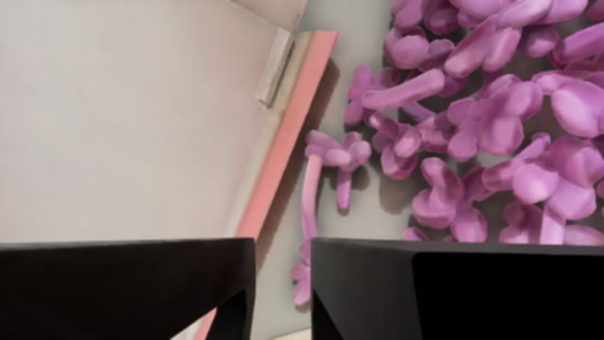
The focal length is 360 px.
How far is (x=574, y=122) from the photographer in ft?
0.368

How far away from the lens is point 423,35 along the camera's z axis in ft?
0.531

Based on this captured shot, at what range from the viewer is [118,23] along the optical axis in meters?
0.155

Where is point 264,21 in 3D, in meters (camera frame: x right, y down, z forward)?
(-0.018, -0.072, 0.176)

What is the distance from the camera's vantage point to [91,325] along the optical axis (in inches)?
0.94

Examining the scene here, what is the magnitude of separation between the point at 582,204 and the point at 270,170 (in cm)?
12.9

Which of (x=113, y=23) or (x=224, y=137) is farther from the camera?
(x=224, y=137)

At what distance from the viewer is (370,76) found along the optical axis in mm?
174

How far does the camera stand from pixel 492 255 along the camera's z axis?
3.5 cm

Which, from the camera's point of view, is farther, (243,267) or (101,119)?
(101,119)

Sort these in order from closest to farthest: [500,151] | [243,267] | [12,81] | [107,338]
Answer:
[107,338], [243,267], [500,151], [12,81]

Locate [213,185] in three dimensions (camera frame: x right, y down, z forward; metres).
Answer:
(-0.046, 0.008, 0.189)

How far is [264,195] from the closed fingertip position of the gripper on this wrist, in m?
0.097

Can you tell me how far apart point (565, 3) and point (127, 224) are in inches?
7.89

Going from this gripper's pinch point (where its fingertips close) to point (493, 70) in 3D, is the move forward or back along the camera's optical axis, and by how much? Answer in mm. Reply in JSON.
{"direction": "forward", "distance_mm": 41}

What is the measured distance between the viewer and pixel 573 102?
4.44 inches

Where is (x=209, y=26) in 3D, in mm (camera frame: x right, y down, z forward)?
(-43, -66, 168)

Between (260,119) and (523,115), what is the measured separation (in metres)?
0.118

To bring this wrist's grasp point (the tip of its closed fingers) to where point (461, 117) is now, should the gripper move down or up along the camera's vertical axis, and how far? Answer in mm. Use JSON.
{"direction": "up", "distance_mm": 43}

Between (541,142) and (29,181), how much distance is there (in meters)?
0.228

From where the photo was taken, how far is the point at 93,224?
0.174 metres

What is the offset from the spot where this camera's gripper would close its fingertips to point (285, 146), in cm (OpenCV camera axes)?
(-0.4, -3.4, 9.1)

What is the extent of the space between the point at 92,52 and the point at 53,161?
5.2 centimetres

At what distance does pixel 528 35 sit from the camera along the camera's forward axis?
0.425ft

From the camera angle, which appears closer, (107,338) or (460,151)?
(107,338)

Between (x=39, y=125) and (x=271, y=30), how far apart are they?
0.112 meters

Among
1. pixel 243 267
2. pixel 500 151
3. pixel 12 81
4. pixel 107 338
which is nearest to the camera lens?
pixel 107 338
